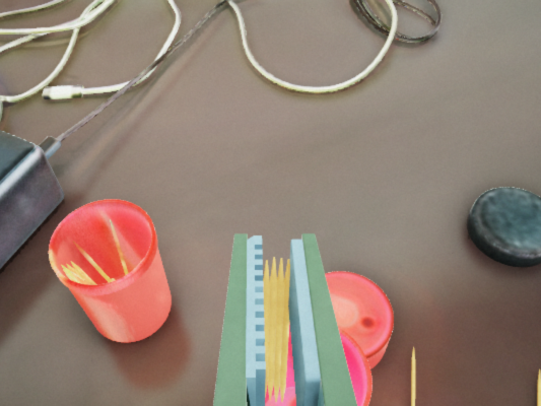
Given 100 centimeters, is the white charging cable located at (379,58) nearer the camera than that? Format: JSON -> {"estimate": true}
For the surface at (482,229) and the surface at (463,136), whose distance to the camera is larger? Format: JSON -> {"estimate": "surface at (463,136)"}
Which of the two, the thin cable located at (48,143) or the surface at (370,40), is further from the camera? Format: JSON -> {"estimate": "surface at (370,40)"}
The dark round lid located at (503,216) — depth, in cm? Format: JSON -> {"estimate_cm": 32.6}
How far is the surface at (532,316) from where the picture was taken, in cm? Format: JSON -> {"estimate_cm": 30.1}
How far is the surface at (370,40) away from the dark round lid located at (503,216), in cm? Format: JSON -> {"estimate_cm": 20.3}
